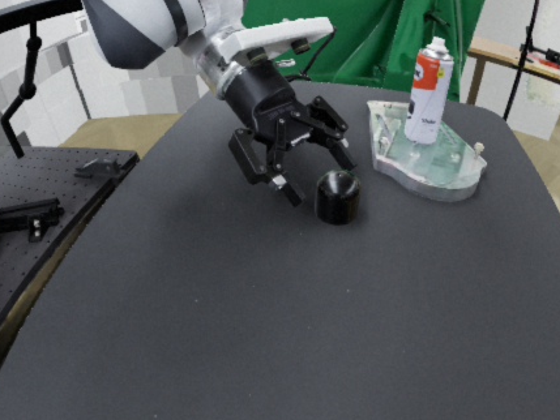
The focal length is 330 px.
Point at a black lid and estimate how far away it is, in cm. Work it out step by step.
Location: (330, 204)
Opposite edges: (335, 225), (340, 168)
Apparent span = sqrt((340 - 335)^2 + (225 - 168)^2) = 57 px
Actual span: about 6.6 cm
Depth = focal length * actual span / apparent span = 330 * 6.6 / 57 = 38.2 cm
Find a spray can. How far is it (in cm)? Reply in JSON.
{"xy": [435, 67], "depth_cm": 36.8}
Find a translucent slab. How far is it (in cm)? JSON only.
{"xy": [400, 159], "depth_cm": 43.9}
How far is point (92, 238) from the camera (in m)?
0.374
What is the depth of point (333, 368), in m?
0.267
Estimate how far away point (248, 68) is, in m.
0.331
